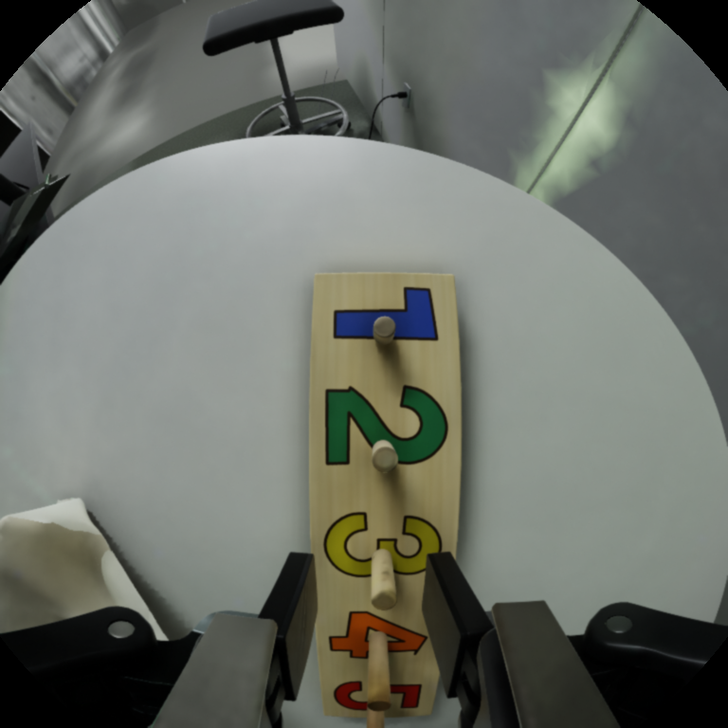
Q: Measured only along the gripper's pointing direction, how far away from the fingertips is the spot at (646,461)? [metres] Use a full sentence.
A: Along the gripper's pointing direction, the spot at (646,461) lies ahead of the fingertips by 0.035m.
Q: Side offset from my fingertips to the spot at (646,461)? [metres] Use a full sentence.
A: Measured sideways from the fingers, the position of the spot at (646,461) is 0.148m to the right.
Q: Determine the left-right offset of the spot at (116,277) from the fingertips. [metres] Use a full sentence.
A: In the left-right direction, the spot at (116,277) is displaced from the claw by 0.143m to the left.
Q: How far ahead, along the approach direction, is the spot at (116,277) from the gripper fingers? [metres] Use a full sentence.
A: The approach depth from the fingertips to the spot at (116,277) is about 0.045m.
Q: Give the straight-line distance between the spot at (571,368) and the tool tip. [metres] Use a full sentence.
A: Measured from the fingertips, the spot at (571,368) is 0.120m away.
